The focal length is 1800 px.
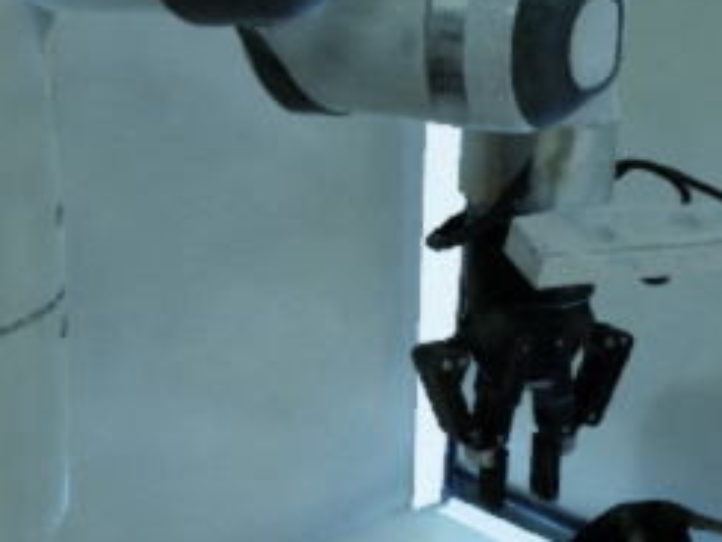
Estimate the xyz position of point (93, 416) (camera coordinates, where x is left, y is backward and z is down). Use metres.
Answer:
(0.205, -1.403, 0.112)

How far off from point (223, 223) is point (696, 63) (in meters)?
0.397

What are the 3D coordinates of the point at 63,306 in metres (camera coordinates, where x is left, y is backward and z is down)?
(0.083, -0.513, 0.010)

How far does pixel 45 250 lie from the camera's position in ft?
1.623

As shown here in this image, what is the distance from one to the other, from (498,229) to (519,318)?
0.190ft

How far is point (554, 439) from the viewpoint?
1039 mm

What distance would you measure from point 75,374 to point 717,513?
21.07 inches

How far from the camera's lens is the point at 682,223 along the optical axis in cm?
95.0

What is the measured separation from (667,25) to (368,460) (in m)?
0.499

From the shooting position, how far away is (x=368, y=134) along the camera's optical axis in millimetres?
1546

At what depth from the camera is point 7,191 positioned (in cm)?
47.5

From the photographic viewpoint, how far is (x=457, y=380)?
0.991 m

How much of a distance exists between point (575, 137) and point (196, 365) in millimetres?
591

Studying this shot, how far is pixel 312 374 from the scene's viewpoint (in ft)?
5.154

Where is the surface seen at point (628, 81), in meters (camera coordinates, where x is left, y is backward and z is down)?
(-0.219, -1.460, -0.155)

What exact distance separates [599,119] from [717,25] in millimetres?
463

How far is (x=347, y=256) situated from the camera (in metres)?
1.566

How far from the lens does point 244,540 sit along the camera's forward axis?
5.124 feet
